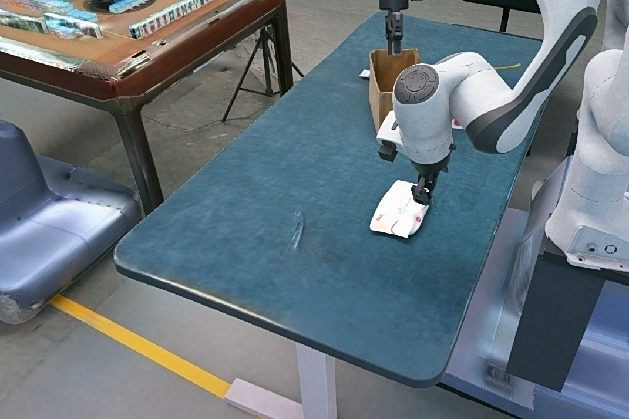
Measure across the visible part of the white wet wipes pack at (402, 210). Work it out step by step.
Real size ≈ 10.5 cm
Opposite edges: (380, 201), (422, 219)
Apparent size = √((422 - 380)² + (219 - 201)²) = 46 px
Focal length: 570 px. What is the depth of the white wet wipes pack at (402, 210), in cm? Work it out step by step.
Distance = focal length · real size / apparent size = 570 · 10.5 / 46 = 130.1 cm
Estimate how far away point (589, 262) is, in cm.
113.8
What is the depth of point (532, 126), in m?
1.58
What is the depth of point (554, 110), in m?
3.07
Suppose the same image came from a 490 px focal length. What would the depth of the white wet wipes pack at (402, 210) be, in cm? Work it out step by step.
Distance = focal length · real size / apparent size = 490 · 10.5 / 46 = 111.8 cm
